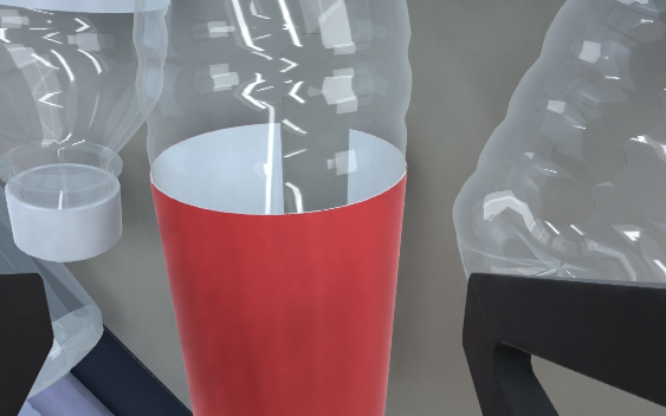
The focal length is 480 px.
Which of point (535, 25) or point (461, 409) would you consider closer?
point (535, 25)

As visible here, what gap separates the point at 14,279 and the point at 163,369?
0.516 feet

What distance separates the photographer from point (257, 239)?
0.315 feet

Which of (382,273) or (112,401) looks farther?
(112,401)

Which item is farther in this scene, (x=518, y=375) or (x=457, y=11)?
(x=457, y=11)

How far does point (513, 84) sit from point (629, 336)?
0.317ft

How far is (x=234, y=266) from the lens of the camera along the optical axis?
10.0cm

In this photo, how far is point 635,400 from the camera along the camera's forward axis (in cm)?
15.8

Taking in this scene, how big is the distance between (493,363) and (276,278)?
0.150 feet

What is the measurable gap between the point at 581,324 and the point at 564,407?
13.9 cm

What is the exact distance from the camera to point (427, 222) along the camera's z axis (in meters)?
0.151

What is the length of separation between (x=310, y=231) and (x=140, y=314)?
0.141 meters

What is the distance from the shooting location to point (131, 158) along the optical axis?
6.71 inches

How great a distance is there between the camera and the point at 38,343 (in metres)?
0.081

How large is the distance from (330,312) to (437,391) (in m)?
0.093

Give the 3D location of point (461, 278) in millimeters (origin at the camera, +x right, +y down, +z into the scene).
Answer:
(41, 23, 156)

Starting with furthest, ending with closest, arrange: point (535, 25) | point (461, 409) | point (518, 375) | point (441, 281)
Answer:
point (461, 409) > point (441, 281) > point (535, 25) > point (518, 375)

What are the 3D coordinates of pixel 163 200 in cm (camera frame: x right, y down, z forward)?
(-3.7, -0.1, 10.3)

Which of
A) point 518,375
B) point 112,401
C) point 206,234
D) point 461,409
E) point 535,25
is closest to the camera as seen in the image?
point 518,375

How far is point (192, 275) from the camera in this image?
106mm

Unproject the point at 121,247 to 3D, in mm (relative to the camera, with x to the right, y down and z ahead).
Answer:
(-85, 16, 190)

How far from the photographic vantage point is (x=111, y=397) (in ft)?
0.771

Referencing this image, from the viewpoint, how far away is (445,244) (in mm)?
152
